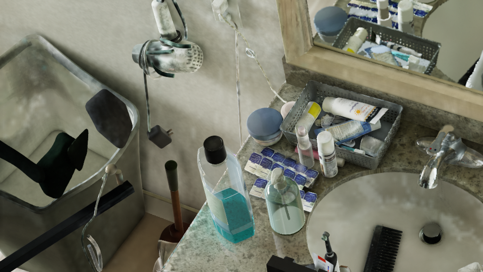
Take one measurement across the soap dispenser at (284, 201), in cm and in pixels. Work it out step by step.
True size ~ 7.2 cm
Edge pixels: (266, 205), (300, 198)
Apparent size = sqrt((300 - 266)**2 + (205 - 198)**2) = 35 px
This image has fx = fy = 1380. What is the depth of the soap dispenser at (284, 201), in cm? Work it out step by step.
Depth = focal length * true size / apparent size = 1380 * 7.2 / 35 = 283.9 cm
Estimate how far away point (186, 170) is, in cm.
371.2
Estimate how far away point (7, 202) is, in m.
3.50
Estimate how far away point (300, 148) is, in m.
2.93
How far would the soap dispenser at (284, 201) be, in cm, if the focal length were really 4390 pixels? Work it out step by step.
Depth = focal length * true size / apparent size = 4390 * 7.2 / 35 = 903.1 cm
